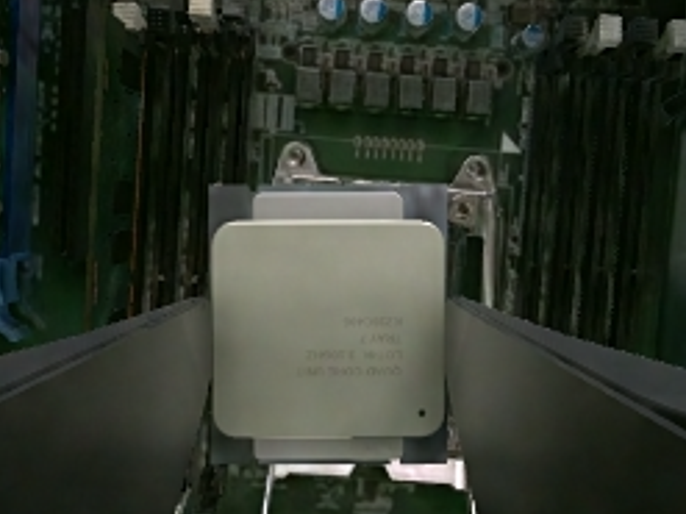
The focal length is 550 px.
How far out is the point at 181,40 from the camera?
157 millimetres

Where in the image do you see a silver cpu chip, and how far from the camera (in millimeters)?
[329, 373], 101 millimeters

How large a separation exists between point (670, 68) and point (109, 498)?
0.174m

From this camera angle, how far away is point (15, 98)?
0.159 meters

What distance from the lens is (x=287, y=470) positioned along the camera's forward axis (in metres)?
0.167

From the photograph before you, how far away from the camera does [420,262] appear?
3.90 inches

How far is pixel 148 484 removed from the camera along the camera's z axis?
0.075m

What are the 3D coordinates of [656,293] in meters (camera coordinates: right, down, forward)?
(0.100, 0.011, 0.176)

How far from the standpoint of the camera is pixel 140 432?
71 millimetres

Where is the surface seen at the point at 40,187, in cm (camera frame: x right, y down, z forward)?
(-9.5, -2.2, 17.1)

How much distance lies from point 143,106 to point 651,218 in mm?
161

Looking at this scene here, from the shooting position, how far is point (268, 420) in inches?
3.98

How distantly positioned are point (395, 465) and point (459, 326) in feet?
0.308

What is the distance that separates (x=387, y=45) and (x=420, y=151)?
0.034 meters

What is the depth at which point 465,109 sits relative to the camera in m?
0.166
